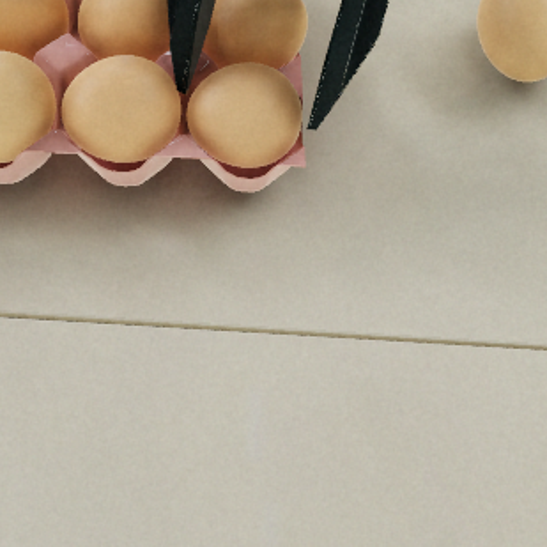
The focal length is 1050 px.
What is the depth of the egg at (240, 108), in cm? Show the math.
Physical span ≈ 4.2 cm
Edges: (208, 76), (285, 153)
Span in the image = √((285 - 208)² + (153 - 76)²) = 109 px
Distance = focal length · physical span / span in the image = 1050 · 4.2 / 109 = 40.5 cm
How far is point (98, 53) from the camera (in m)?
0.424
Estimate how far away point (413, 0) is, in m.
0.508
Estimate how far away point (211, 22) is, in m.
0.426
